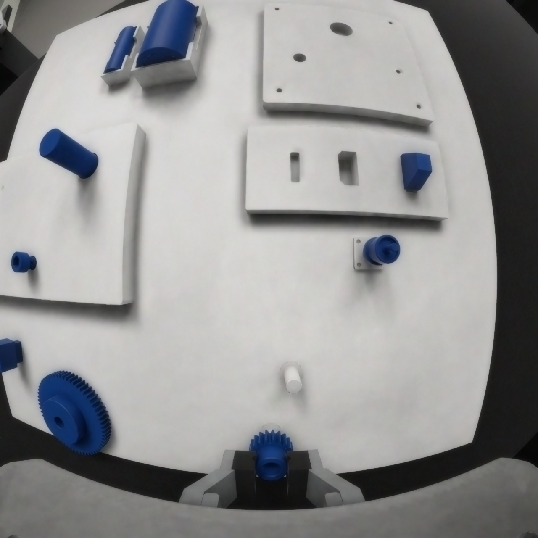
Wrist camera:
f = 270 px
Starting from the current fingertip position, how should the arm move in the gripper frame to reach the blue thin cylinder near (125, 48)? left by 0.105 metres / up by 0.252 metres / forward by 0.016 metres
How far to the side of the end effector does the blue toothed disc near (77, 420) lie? left by 0.121 metres
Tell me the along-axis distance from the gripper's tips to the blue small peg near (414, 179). 0.010 metres
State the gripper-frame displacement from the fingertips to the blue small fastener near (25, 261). left by 0.147 metres / up by 0.097 metres / forward by 0.005 metres
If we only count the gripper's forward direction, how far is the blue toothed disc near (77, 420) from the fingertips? 0.013 metres
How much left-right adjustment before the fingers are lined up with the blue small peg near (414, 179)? right by 0.075 metres
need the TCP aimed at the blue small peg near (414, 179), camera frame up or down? up
